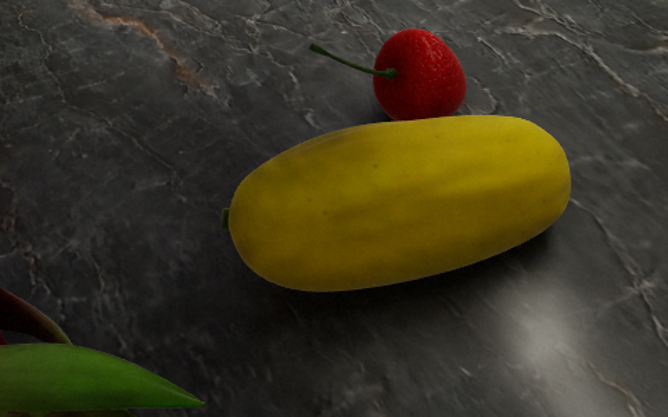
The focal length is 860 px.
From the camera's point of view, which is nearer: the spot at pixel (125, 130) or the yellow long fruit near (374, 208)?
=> yellow long fruit near (374, 208)
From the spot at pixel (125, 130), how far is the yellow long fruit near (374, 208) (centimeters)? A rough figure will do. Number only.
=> 15
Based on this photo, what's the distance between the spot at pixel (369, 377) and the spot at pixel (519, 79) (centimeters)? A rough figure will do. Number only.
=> 18
